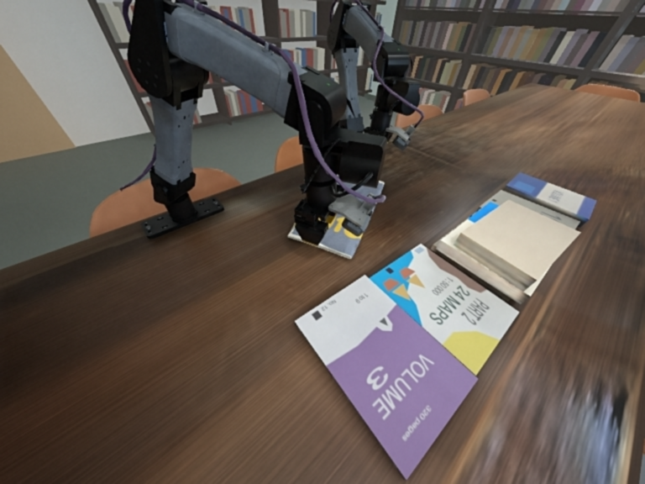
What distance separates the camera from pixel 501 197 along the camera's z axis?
734 millimetres

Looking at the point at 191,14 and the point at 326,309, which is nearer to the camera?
the point at 191,14

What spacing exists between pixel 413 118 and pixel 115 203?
1502mm

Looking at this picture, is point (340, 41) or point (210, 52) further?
point (340, 41)

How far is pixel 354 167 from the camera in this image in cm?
33.4

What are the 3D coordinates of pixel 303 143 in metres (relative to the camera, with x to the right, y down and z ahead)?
(-0.027, -0.139, 0.323)

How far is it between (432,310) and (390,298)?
3.25 inches

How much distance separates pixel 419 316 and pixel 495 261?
7.72 inches

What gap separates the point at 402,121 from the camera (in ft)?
4.35

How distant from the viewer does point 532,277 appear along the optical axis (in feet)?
1.39

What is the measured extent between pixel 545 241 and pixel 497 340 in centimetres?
25.3

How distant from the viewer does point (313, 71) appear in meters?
0.31

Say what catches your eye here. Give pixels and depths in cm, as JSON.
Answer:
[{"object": "book", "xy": [453, 262], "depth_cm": 55.1}]

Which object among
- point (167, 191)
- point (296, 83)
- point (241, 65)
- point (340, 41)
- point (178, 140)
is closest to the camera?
point (296, 83)

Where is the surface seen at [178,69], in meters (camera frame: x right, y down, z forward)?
(-0.213, -0.256, 0.340)

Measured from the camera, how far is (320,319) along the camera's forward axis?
431mm

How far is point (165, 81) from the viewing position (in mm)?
329

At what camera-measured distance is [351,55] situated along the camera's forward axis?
2.382ft
